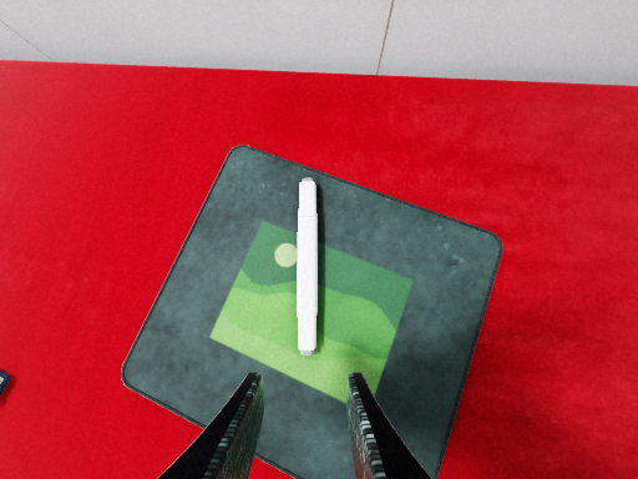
The actual distance between the white pen @ (305, 242) and point (598, 358) is close to 25.7 centimetres.
The range from the camera to point (152, 236) is 21.9 centimetres.
Looking through the camera, the white pen @ (305, 242) is about 19.0 centimetres away.
In this image, the depth of point (381, 175) is roughly 21.5 centimetres.
Measured in 3D, the distance from point (381, 175) to point (530, 327) is 18.2 centimetres.
The depth of point (415, 366) is 18.3 centimetres.
Taking depth into account, point (21, 439) and point (528, 406) are 43.5 centimetres apart.
The depth at point (530, 327) is 18.5 centimetres.
